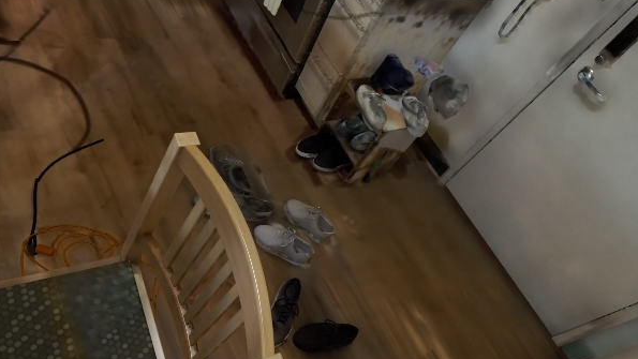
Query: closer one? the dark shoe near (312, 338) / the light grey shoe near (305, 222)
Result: the dark shoe
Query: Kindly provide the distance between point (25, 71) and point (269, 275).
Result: approximately 1.26 meters
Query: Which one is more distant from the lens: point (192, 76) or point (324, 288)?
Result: point (192, 76)
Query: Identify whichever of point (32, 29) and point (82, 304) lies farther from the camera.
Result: point (32, 29)
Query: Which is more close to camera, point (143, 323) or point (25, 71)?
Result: point (143, 323)
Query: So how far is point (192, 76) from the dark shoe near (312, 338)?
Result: approximately 1.33 meters
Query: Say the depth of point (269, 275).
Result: approximately 1.72 meters
